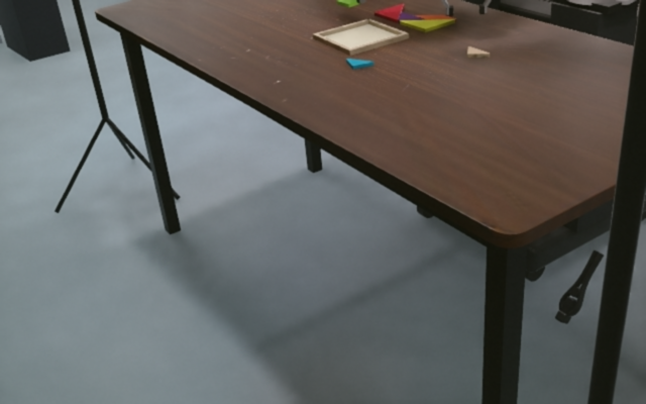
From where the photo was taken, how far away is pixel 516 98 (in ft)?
4.366

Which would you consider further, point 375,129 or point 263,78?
point 263,78

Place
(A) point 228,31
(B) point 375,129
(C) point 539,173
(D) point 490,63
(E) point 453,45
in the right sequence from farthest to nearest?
1. (A) point 228,31
2. (E) point 453,45
3. (D) point 490,63
4. (B) point 375,129
5. (C) point 539,173

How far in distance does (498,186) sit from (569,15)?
34.74 inches

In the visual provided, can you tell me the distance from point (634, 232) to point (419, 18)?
120.9 centimetres

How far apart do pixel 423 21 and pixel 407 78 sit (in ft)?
1.081

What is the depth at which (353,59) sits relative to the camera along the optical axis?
5.179 ft

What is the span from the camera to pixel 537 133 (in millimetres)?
1203

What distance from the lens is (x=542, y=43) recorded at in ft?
5.115

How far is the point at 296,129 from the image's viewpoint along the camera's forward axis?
133.3 centimetres

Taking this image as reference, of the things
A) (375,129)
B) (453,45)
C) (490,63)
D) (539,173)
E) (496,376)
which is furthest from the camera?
(453,45)

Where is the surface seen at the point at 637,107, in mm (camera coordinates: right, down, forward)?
(244, -73, 576)

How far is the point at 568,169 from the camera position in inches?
43.14

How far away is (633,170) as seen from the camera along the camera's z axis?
60.2 cm

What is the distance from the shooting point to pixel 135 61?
2146 mm

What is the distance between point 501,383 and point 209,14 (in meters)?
1.256

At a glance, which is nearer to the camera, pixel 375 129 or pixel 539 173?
pixel 539 173

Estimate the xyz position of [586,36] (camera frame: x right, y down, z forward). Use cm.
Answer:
(55.9, -34.9, 157.3)

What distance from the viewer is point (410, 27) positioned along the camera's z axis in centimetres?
172.7

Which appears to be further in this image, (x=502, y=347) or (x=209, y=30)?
(x=209, y=30)

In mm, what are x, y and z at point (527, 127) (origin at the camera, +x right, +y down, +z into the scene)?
(337, -122, 1226)

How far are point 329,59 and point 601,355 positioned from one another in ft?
3.361

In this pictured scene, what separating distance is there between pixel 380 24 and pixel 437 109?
0.483 metres
